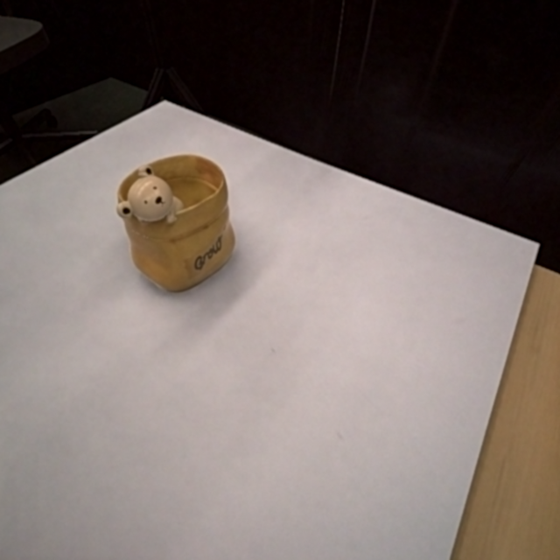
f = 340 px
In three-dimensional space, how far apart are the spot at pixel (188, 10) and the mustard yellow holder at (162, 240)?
About 177.3cm apart.
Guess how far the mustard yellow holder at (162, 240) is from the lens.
It's roughly 23.7cm from the lens.
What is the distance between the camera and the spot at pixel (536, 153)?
That's 99.7cm.
